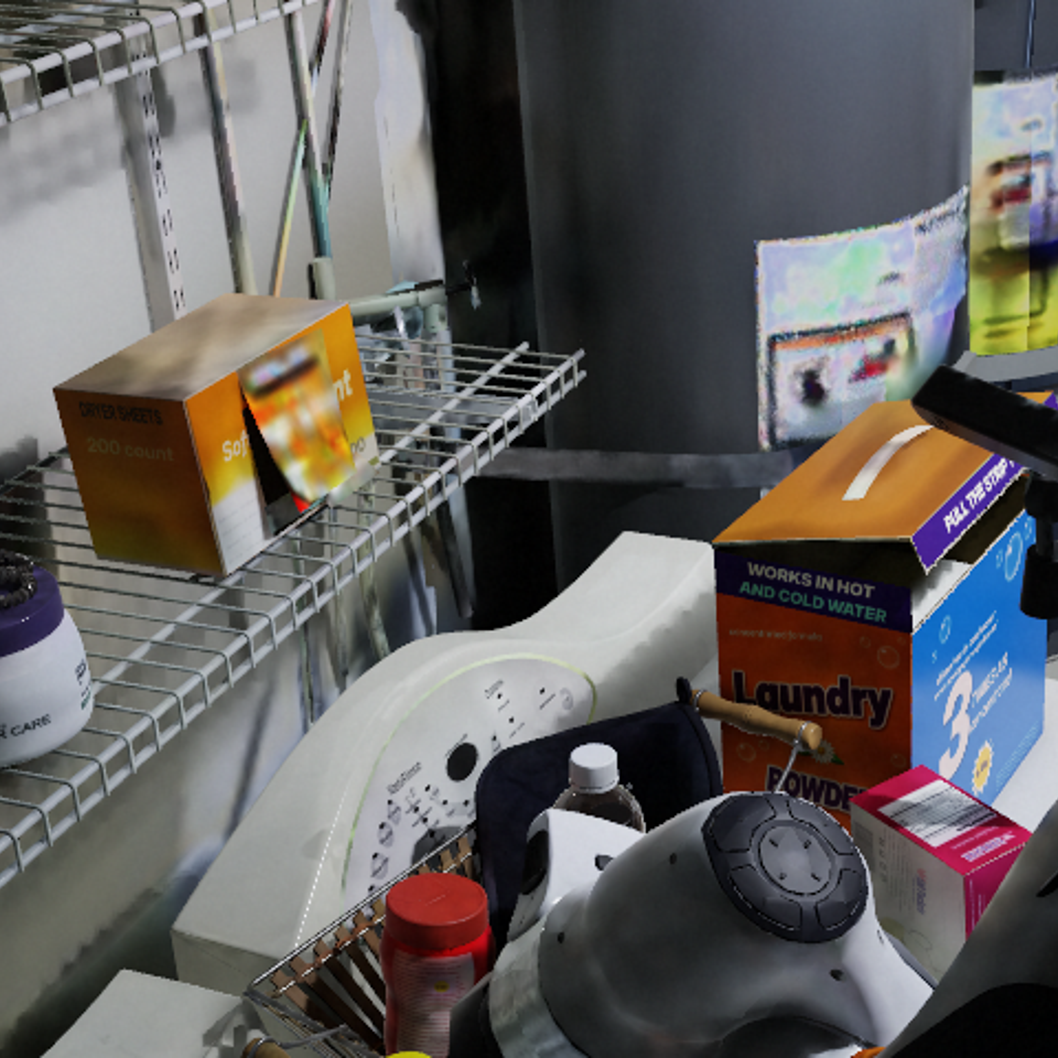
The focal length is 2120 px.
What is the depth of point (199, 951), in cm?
142.4
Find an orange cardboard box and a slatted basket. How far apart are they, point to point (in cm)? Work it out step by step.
Orange cardboard box: at (239, 406), depth ≈ 136.1 cm
Slatted basket: at (305, 1026), depth ≈ 129.9 cm
Offset across the image ≈ 38.7 cm
Depth offset = 136.1 - 129.9 = 6.2 cm
Distance = √(offset across the image² + depth offset²) = √(38.7² + 6.2²) = 39.2 cm
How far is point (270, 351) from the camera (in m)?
1.385
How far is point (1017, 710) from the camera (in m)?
1.703
